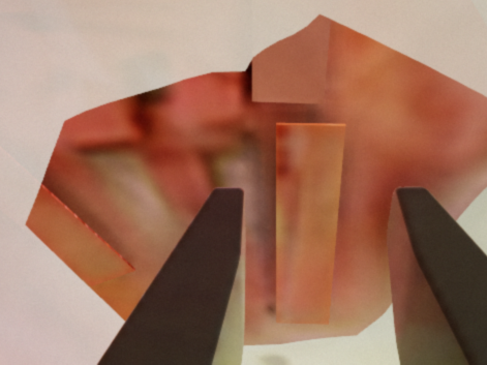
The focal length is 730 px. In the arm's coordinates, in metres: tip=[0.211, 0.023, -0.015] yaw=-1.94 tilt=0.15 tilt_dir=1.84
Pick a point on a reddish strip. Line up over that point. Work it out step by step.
Reddish strip: pixel (297, 200)
Where the gripper would land: (321, 162)
Error right in the image ≈ -0.003 m
Error up in the image ≈ -0.008 m
Image right, in the arm's axes = (cos(yaw), sin(yaw)) = (cos(-1.94), sin(-1.94)) = (-0.361, -0.933)
Image up, in the arm's axes = (-sin(yaw), cos(yaw)) = (0.933, -0.361)
Move = error right × image right + error up × image up = -0.003 × (-0.361, -0.933) + (-0.008) × (0.933, -0.361) = (-0.006, 0.006) m
New position = tip + move = (0.211, 0.023) + (-0.006, 0.006) = (0.205, 0.029) m
Length of the move = √((-0.006)² + 0.006²) = 0.008 m
Lined up to begin with (within 0.02 m)? 0.008 < 0.02, so yes
